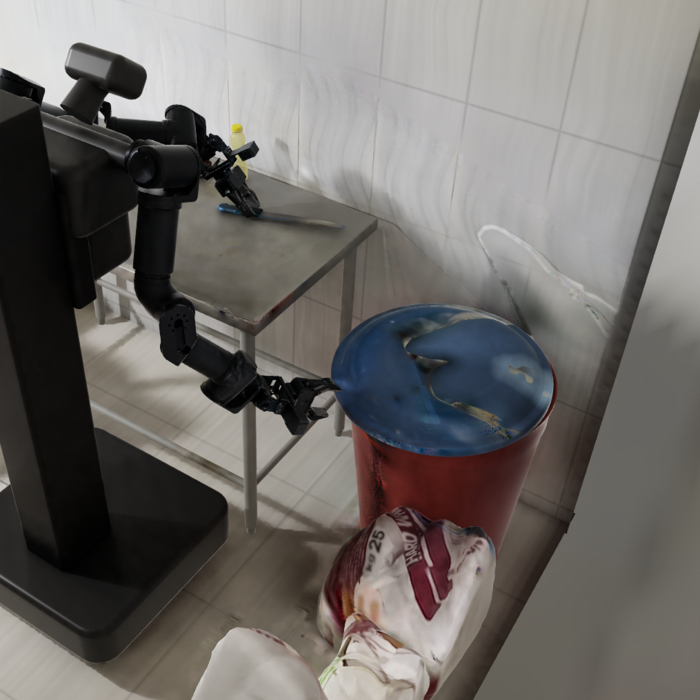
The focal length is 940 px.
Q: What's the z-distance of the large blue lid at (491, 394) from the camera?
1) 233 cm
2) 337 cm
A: 1) 233 cm
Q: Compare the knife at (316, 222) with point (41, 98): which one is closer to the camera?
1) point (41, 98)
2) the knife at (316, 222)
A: 1) point (41, 98)
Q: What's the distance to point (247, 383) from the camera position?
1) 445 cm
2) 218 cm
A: 2) 218 cm
